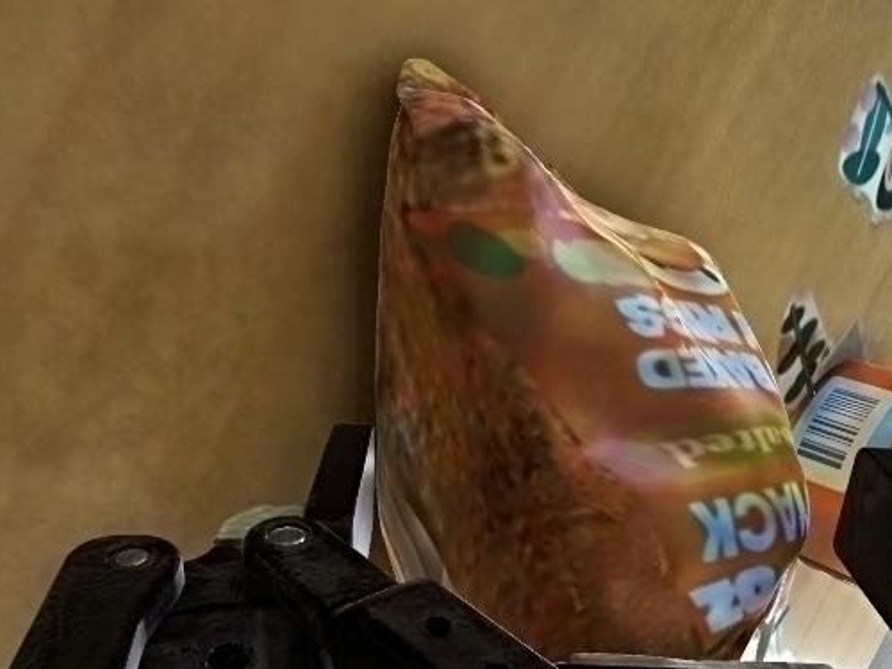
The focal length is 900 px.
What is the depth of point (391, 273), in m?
0.161
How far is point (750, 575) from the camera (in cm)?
13.6
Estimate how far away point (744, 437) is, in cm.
14.0
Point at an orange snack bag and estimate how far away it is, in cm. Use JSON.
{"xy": [530, 405], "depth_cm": 13.8}
